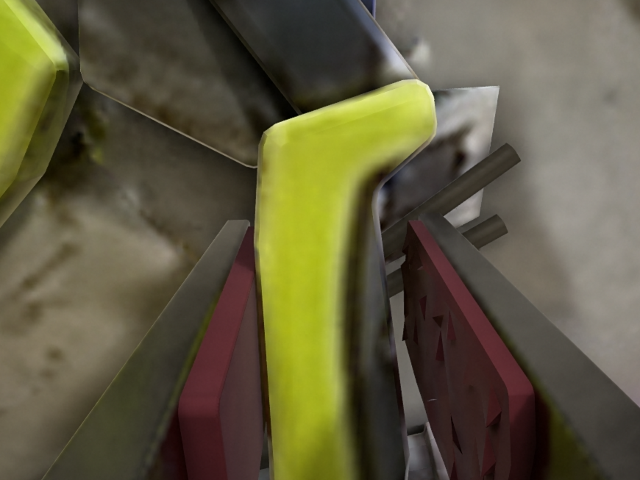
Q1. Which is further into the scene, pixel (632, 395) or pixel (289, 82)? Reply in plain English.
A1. Between pixel (632, 395) and pixel (289, 82), the one lying at greater depth is pixel (632, 395).

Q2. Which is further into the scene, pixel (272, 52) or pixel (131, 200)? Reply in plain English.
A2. Between pixel (272, 52) and pixel (131, 200), the one lying at greater depth is pixel (131, 200).

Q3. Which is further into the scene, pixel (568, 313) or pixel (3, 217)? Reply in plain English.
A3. Between pixel (568, 313) and pixel (3, 217), the one lying at greater depth is pixel (568, 313).

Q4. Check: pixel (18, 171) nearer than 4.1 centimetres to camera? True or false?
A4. False

